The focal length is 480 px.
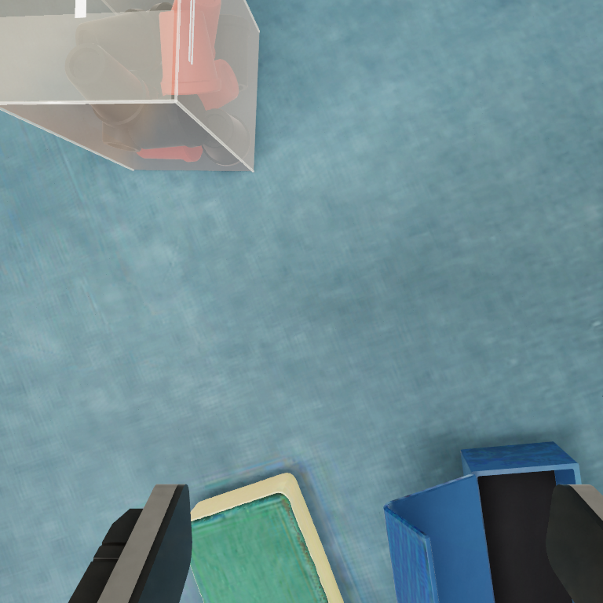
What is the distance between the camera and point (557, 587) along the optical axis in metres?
0.27

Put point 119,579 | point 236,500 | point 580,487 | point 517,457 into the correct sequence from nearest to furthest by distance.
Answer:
1. point 119,579
2. point 580,487
3. point 517,457
4. point 236,500

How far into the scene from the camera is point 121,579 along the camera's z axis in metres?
0.08

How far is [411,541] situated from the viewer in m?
0.20

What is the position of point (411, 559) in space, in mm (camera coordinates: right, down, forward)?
(46, 108, 199)

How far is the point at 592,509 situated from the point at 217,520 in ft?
0.70

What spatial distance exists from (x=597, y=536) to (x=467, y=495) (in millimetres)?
150

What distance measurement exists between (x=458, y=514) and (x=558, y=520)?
13.5cm

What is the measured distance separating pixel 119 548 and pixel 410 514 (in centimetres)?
16.3

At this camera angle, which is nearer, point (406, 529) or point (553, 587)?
point (406, 529)

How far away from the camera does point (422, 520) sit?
22.5 centimetres

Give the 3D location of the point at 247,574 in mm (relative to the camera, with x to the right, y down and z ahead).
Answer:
(-30, 152, 266)

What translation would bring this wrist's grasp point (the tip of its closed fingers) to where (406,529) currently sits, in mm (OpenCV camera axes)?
(28, 46, 81)

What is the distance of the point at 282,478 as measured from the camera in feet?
0.93

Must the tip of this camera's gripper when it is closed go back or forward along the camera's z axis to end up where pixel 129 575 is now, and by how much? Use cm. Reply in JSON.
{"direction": "back", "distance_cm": 3.7}

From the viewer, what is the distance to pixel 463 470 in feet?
0.89

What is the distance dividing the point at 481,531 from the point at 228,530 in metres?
0.14

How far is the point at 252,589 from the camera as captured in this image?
26.5 centimetres

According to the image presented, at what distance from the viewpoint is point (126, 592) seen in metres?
0.08

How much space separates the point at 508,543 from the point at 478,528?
51mm

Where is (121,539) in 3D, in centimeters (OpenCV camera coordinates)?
(-3.6, 4.8, 9.6)

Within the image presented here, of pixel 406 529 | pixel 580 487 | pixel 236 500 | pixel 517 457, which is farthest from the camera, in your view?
pixel 236 500

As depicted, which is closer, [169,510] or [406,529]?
[169,510]

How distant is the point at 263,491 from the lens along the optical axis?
0.27 metres

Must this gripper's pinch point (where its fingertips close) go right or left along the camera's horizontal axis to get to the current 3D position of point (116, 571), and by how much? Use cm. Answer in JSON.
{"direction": "left", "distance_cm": 4.9}

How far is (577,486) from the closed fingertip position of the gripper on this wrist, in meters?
0.05
